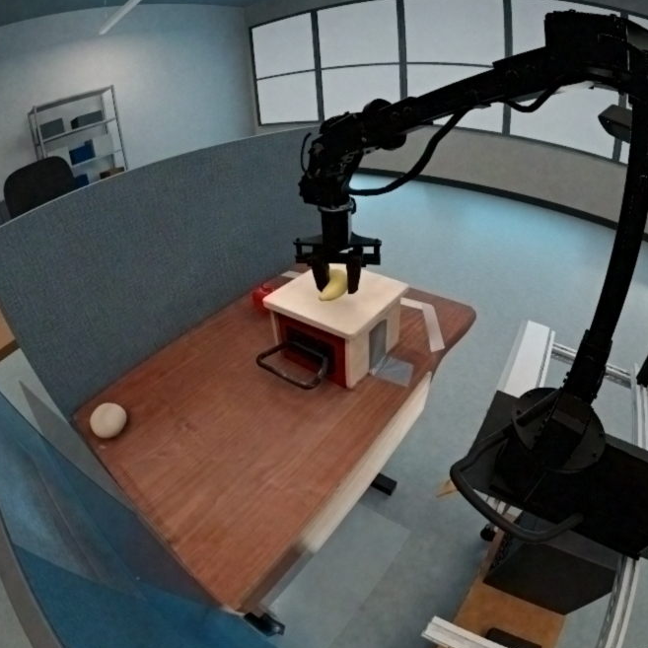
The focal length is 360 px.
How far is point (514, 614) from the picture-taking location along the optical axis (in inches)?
22.26

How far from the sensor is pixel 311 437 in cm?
41.9

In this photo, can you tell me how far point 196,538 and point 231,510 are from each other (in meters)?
0.049

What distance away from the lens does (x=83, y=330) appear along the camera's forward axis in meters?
0.450

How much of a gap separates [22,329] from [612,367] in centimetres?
89.8

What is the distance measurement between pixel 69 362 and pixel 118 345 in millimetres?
88

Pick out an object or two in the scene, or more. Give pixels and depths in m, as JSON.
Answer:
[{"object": "drawer", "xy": [294, 334], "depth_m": 0.496}, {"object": "yellow toy banana", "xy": [335, 276], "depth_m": 0.430}, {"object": "wooden box", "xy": [330, 318], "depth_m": 0.443}, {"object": "white ovoid", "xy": [101, 421], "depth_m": 0.405}]

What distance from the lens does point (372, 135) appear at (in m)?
0.275

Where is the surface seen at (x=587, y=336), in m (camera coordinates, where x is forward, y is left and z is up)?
(0.220, -0.195, -0.007)

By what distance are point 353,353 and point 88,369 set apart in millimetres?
400

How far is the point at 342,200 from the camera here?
37.0 centimetres

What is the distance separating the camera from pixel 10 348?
631mm

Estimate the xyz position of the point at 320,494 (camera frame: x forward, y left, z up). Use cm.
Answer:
(35.4, 0.4, -18.0)

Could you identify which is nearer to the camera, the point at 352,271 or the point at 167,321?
the point at 352,271

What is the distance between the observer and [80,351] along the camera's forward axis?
45.3cm

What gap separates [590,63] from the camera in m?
0.120

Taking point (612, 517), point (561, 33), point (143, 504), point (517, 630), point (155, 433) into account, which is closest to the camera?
point (561, 33)

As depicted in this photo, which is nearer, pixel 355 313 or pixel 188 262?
pixel 355 313
